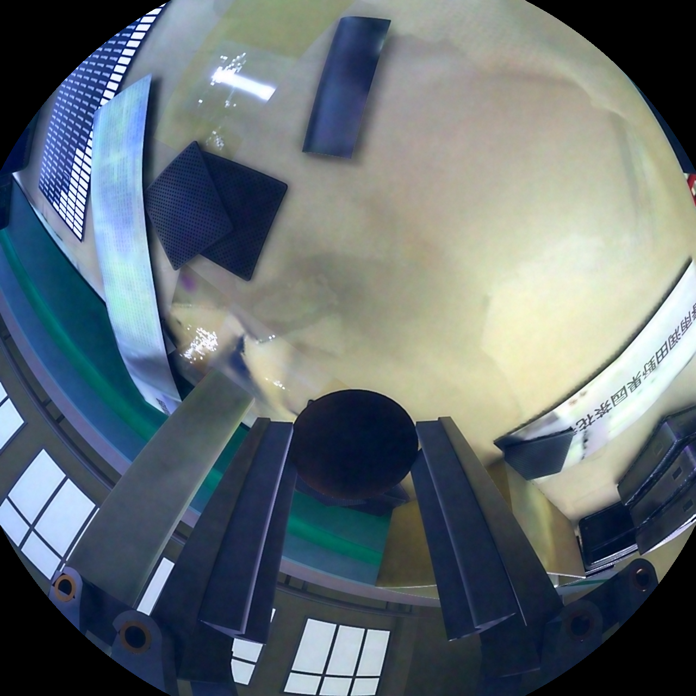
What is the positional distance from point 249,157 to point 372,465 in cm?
13.6

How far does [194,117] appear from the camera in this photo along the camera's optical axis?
8.4 cm

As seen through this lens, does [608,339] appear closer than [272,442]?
No

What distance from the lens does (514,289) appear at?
0.10 meters

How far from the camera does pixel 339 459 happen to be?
0.08 m

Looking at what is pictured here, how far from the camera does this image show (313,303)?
129 mm

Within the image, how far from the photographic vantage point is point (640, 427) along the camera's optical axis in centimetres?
11.9

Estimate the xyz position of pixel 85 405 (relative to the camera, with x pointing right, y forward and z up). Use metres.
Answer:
(-0.525, 0.345, -0.116)

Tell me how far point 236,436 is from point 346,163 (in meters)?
0.22

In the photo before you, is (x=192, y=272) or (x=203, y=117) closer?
(x=203, y=117)

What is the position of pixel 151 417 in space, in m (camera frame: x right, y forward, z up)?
(-0.228, 0.247, -0.081)

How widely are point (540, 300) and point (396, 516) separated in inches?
8.33

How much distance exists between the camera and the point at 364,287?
0.12m

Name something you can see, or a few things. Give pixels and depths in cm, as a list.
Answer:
- white printed sheet (602, 407): 11.9 cm
- black round disc (362, 436): 8.0 cm
- whitish sheet strip (124, 285): 14.4 cm
- dark curved cover (358, 50): 5.7 cm
- grille (529, 467): 15.6 cm

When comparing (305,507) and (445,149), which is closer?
(445,149)

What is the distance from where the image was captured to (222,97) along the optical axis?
0.08 meters

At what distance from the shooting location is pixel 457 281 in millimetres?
108
